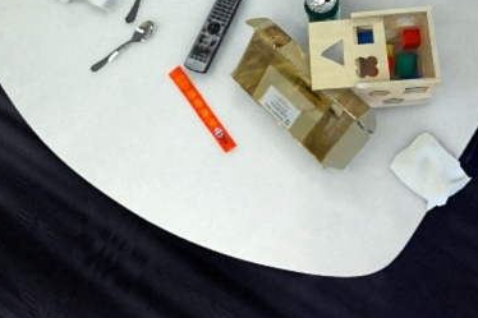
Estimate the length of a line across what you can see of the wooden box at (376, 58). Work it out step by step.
True size ≈ 21.3 cm
Opposite edges: (310, 65), (438, 53)
Size in the image = √((438 − 310)² + (65 − 53)²) = 129 px
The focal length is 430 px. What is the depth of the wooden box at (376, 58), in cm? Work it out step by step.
Depth = focal length × true size / size in the image = 430 × 21.3 / 129 = 71.0 cm
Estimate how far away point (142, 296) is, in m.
1.540
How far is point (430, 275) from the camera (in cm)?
145.2
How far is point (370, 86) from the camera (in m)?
0.718
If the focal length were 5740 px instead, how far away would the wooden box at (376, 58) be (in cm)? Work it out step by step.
Depth = focal length × true size / size in the image = 5740 × 21.3 / 129 = 947.8 cm
